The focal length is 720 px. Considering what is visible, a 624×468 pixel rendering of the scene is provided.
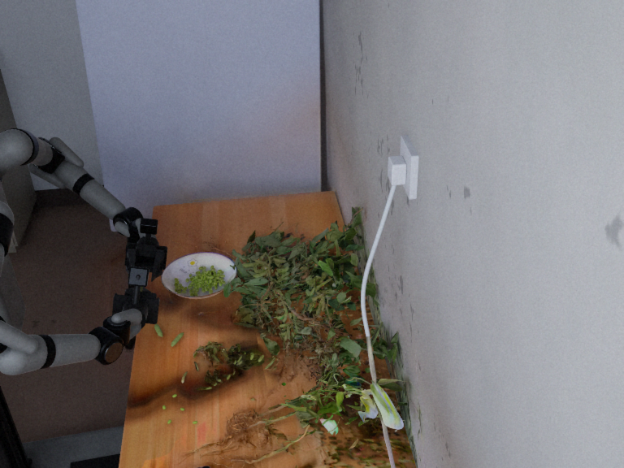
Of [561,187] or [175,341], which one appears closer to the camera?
[561,187]

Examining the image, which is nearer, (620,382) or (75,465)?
(620,382)

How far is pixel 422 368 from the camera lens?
1.32 meters

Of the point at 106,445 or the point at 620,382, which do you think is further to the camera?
the point at 106,445

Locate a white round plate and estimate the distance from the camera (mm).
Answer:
(187, 263), 2038 mm

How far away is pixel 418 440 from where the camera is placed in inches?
55.92

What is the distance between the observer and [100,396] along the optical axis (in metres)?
2.67

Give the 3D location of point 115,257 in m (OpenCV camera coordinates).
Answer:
(-0.931, 0.110, 3.411)

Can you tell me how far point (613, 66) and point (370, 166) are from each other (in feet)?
3.74

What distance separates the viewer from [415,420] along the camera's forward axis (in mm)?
1427

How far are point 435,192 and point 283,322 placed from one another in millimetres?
764

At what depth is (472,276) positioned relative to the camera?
3.170 feet

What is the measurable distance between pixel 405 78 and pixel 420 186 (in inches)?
7.68

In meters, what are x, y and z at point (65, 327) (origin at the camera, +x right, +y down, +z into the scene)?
(-1.028, 0.391, 2.996)

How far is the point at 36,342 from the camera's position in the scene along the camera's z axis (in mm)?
1297

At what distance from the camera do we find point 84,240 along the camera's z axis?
354.0cm

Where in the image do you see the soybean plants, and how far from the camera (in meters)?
(396, 420), 1.392 meters

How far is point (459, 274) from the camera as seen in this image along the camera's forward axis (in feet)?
3.37

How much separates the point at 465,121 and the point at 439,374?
1.530ft
